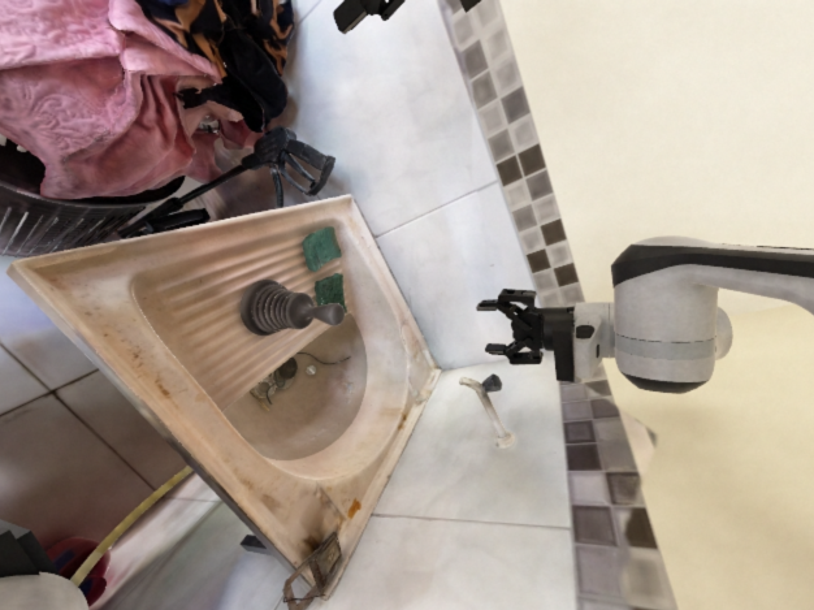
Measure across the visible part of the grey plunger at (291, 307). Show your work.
Physical span ≈ 18.4 cm
Edge pixels: (240, 307), (342, 307)
Span in the image = 342 − 240 = 102 px
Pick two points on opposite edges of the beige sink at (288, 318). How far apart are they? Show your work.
Physical span ≈ 59.4 cm
Edge pixels: (162, 437), (373, 239)
Span in the image = √((373 − 162)² + (437 − 239)²) = 289 px
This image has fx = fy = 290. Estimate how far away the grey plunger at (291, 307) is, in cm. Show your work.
Depth = focal length × physical span / span in the image = 290 × 18.4 / 102 = 52.3 cm
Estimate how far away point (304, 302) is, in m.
0.534
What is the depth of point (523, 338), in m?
0.513
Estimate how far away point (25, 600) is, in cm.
21.4
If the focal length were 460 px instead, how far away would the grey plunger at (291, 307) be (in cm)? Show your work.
Depth = focal length × physical span / span in the image = 460 × 18.4 / 102 = 83.0 cm
